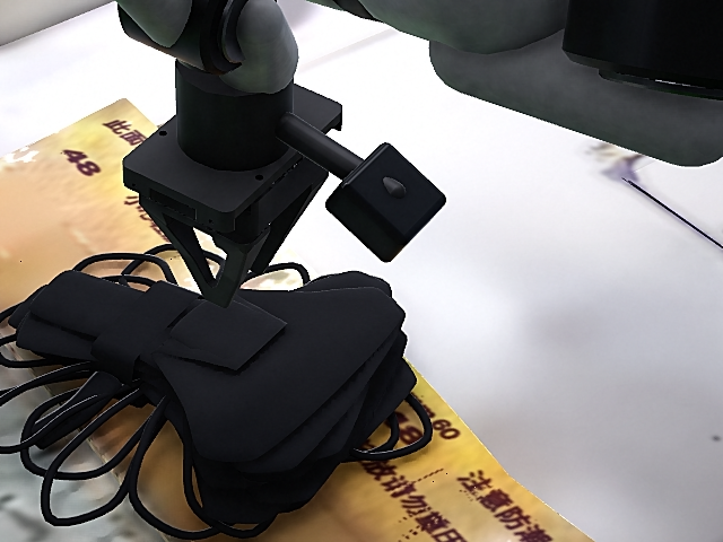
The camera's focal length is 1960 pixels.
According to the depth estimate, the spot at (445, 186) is 129 centimeters from the camera.
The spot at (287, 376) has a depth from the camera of 108 centimeters.
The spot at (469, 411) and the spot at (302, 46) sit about 54 centimeters from each other.
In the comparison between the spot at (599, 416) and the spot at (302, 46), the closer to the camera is the spot at (599, 416).
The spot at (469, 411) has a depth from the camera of 112 centimeters.
